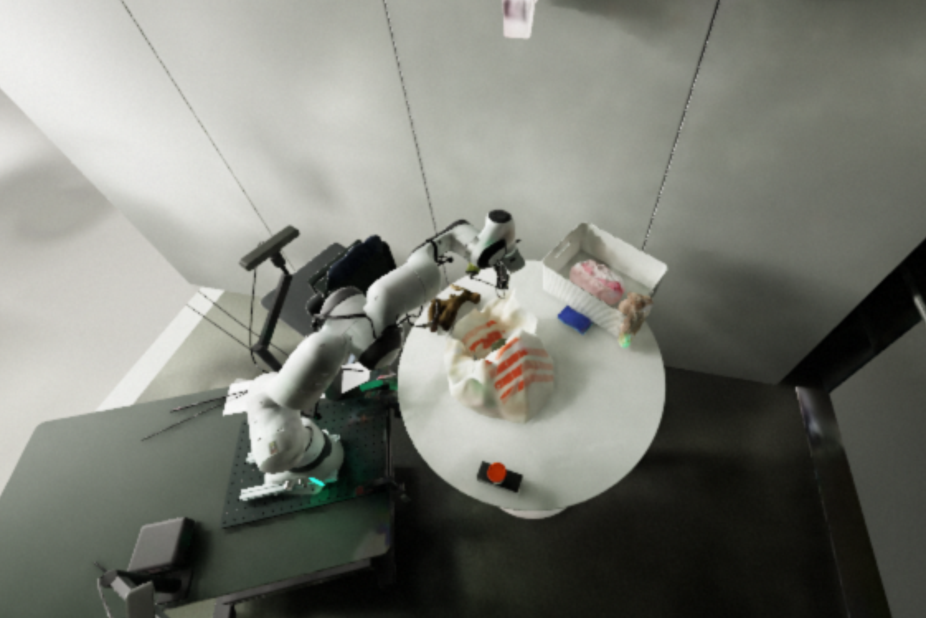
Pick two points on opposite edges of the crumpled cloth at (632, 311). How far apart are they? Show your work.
Actual span ≈ 17.9 cm
Endpoints: (617, 339), (642, 295)
Span in pixels = √((642 − 617)² + (339 − 295)²) = 51 px
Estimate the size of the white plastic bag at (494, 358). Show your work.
Actual span ≈ 41.4 cm
Endpoints: (470, 310), (526, 422)
Span in pixels = √((526 − 470)² + (422 − 310)²) = 125 px
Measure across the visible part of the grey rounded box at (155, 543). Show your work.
Actual span ≈ 13.2 cm
Endpoints: (137, 538), (186, 552)
Span in pixels = √((186 − 137)² + (552 − 538)²) = 51 px
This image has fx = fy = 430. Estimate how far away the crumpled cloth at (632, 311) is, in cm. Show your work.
Depth = focal length × actual span / span in pixels = 430 × 17.9 / 51 = 150.9 cm
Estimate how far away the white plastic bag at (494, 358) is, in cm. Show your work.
Depth = focal length × actual span / span in pixels = 430 × 41.4 / 125 = 142.4 cm
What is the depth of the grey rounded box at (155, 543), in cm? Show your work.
Depth = focal length × actual span / span in pixels = 430 × 13.2 / 51 = 111.3 cm
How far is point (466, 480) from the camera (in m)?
1.244
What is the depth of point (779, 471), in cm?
225.8
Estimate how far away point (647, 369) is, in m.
1.469
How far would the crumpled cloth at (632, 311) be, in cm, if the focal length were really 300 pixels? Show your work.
Depth = focal length × actual span / span in pixels = 300 × 17.9 / 51 = 105.3 cm
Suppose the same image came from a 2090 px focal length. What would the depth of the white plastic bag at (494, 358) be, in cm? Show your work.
Depth = focal length × actual span / span in pixels = 2090 × 41.4 / 125 = 692.2 cm
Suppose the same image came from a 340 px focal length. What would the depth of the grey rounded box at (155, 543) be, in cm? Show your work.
Depth = focal length × actual span / span in pixels = 340 × 13.2 / 51 = 88.0 cm
